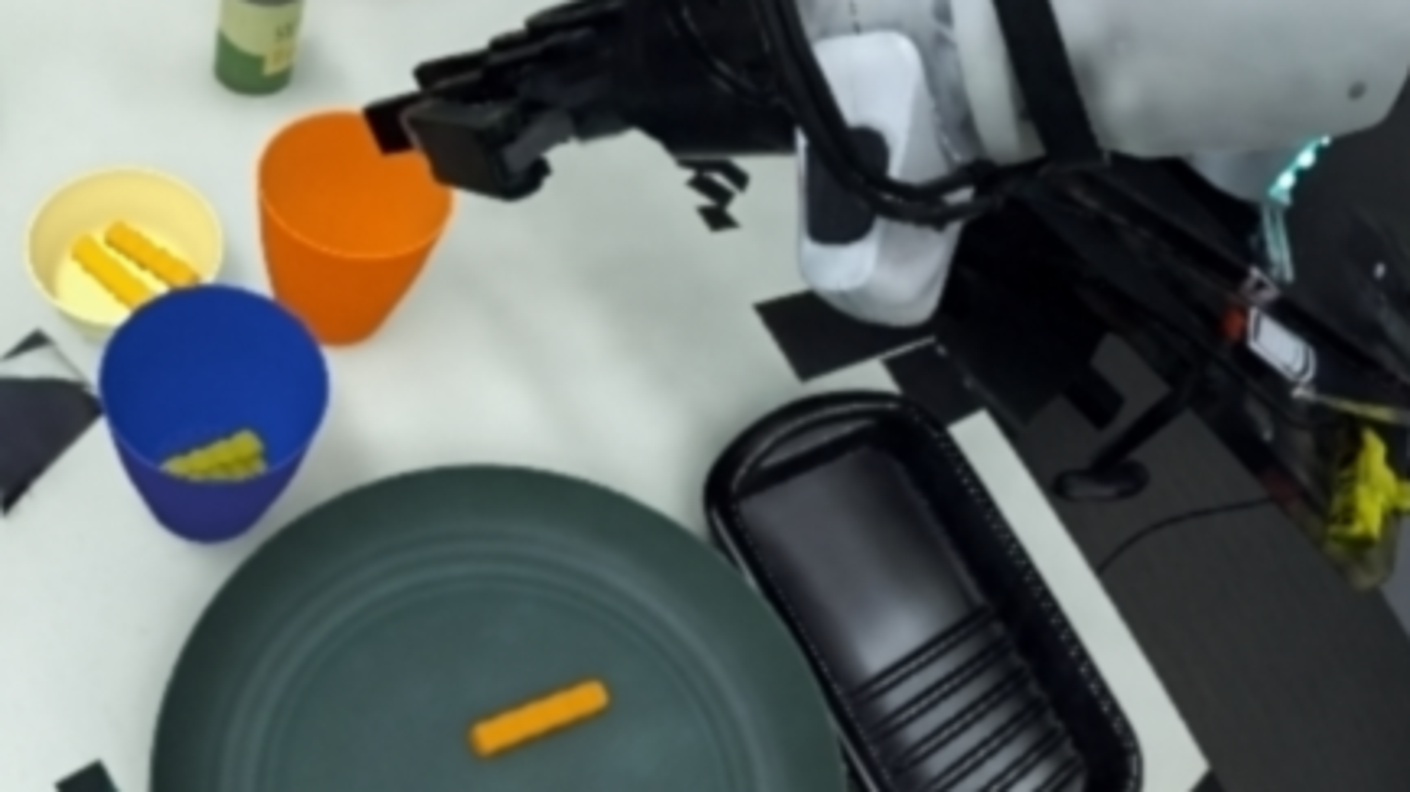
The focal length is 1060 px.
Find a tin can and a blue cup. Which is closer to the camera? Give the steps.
Tin can: pixel (249, 8), depth ≈ 47.9 cm
Blue cup: pixel (262, 366), depth ≈ 38.5 cm
Depths: 38.5 < 47.9
Closer to the camera: blue cup
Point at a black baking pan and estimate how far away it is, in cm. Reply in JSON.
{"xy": [1017, 705], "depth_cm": 44.8}
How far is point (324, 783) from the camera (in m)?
0.340
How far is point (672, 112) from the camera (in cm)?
31.2
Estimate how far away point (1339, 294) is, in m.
0.717
